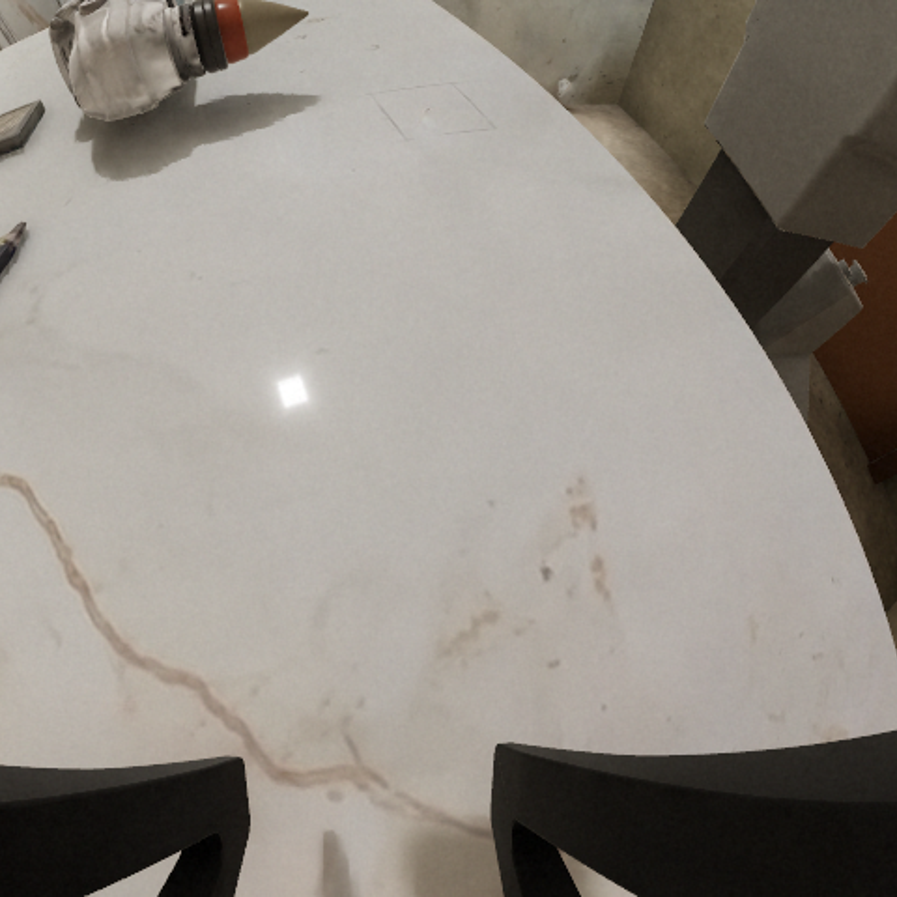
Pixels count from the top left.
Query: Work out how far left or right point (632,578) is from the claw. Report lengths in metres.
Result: right 0.073
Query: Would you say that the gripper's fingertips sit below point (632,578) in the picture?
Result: yes
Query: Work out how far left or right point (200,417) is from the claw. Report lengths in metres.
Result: left 0.053
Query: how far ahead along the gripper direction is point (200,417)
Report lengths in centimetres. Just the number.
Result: 7.2
